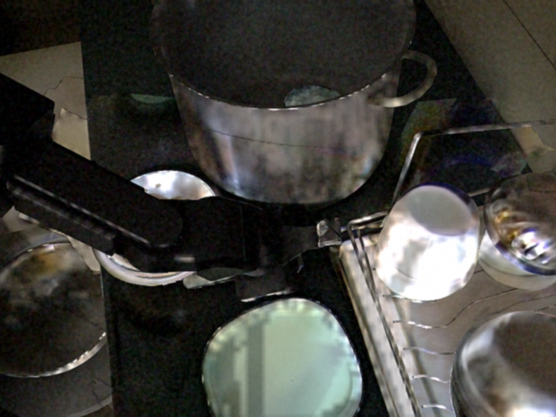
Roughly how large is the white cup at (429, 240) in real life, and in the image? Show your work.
Physical size ≈ 14.0 cm
Edges: (412, 299), (447, 184)
Size in the image = √((447 − 412)² + (299 − 184)²) = 120 px
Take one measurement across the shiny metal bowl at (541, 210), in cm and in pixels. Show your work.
Physical size ≈ 11.6 cm
Edges: (536, 172), (536, 274)
Size in the image = 274 − 172 = 102 px
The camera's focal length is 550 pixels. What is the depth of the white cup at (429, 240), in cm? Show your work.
Depth = focal length × physical size ÷ size in the image = 550 × 14.0 ÷ 120 = 64.2 cm
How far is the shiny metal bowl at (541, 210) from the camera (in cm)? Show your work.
Depth = focal length × physical size ÷ size in the image = 550 × 11.6 ÷ 102 = 62.5 cm
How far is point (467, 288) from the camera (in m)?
0.71
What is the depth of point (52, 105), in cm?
49.7
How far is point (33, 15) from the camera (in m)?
2.15
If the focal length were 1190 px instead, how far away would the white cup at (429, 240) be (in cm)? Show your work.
Depth = focal length × physical size ÷ size in the image = 1190 × 14.0 ÷ 120 = 138.8 cm
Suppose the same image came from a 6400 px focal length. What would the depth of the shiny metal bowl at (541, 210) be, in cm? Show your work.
Depth = focal length × physical size ÷ size in the image = 6400 × 11.6 ÷ 102 = 727.8 cm
